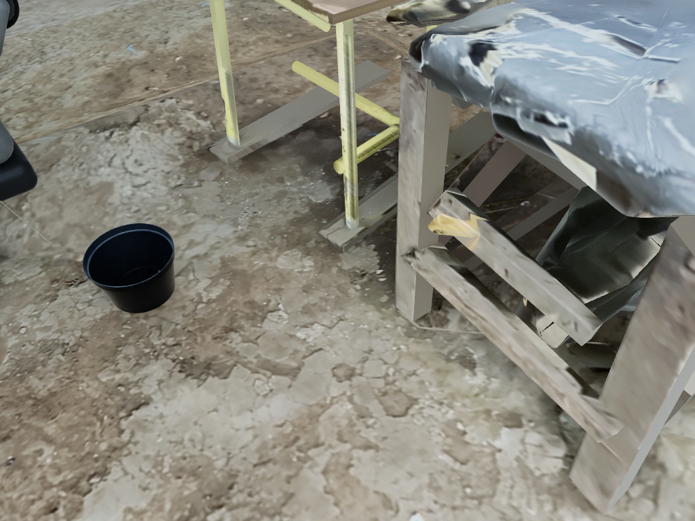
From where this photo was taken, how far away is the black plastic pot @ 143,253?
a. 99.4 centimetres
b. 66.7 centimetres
a.
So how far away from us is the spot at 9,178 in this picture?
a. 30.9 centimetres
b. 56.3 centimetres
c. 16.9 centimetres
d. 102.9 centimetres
d.
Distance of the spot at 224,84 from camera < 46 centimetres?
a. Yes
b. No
b.
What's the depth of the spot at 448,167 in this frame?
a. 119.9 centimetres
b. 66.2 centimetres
a.
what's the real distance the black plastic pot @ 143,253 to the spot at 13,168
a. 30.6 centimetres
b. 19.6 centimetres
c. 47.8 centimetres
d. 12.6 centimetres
a.
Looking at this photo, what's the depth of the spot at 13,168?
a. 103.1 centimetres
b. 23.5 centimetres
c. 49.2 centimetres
a.
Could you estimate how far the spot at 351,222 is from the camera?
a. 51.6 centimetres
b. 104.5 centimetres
b.
